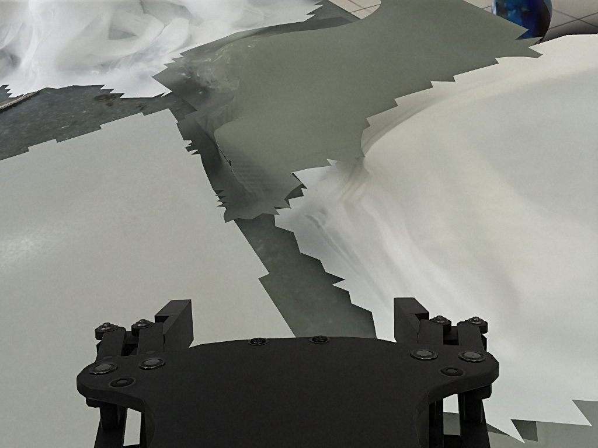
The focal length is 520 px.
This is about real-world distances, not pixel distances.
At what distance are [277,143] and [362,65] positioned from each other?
129 millimetres

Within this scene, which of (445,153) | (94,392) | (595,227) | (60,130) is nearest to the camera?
(94,392)

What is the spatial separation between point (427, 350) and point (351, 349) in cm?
1.7

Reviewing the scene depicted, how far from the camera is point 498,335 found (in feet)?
1.078

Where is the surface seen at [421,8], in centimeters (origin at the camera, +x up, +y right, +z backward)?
(21.5, 12.2, -51.6)

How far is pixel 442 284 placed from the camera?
349mm

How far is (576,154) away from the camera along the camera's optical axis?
0.372 metres

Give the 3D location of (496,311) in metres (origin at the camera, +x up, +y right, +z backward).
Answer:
(-0.057, 0.128, -0.336)

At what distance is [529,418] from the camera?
11.93 inches

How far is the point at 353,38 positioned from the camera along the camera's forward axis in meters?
0.511

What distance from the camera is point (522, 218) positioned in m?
0.363

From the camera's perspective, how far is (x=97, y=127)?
617 millimetres

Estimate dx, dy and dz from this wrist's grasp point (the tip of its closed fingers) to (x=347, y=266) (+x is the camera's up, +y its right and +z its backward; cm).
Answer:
(0.1, 4.0, -22.3)

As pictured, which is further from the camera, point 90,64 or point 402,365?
point 90,64

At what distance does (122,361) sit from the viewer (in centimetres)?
11.7

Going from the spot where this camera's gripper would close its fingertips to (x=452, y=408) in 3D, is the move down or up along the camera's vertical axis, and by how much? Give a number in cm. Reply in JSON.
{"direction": "down", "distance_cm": 7.6}

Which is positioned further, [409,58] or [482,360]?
[409,58]

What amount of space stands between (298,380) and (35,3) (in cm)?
77.1

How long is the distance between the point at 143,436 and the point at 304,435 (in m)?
0.056

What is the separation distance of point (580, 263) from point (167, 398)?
13.06 inches

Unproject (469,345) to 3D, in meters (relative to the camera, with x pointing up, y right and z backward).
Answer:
(-0.031, 0.044, -0.135)

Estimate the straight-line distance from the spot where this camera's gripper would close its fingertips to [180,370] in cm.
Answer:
7.7

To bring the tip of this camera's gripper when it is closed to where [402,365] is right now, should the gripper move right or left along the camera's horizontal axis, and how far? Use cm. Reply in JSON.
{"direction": "right", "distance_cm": 2.4}

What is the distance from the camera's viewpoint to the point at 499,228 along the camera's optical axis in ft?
1.173

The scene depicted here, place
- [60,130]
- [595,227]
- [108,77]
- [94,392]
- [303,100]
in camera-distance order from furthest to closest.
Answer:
[108,77] > [60,130] > [303,100] > [595,227] > [94,392]

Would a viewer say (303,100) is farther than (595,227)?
Yes

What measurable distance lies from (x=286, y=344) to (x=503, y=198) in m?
0.291
